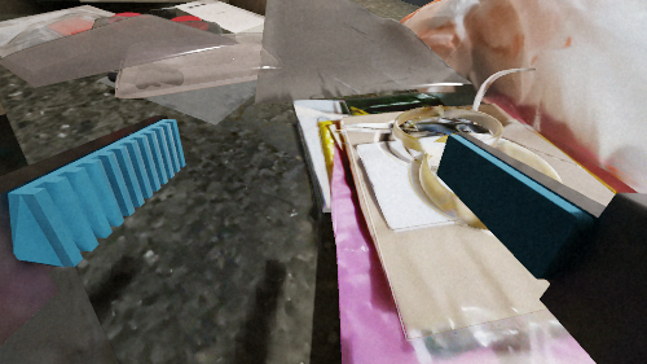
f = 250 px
> What's the depth to the white paper sheet at [397, 201], in cm? Leave out the unit.
20.2
> Does the tan tape ring at [435, 147] lie beyond 10 cm of the camera? Reply YES or NO.
YES
> Could you check if the large empty clear plastic bag at [355, 62] is closer to the camera than 10 cm? Reply YES or NO.
NO
> How far away from the viewer does the brown paper envelope at [489, 283] sit, in cm? Leave out the unit.
15.6
> i need the depth for the spot at [406, 242]
Report lengths in cm. Leave out the unit.
17.8
> what depth is the spot at [646, 70] at
Report lengths in cm. Leave out the unit.
17.8
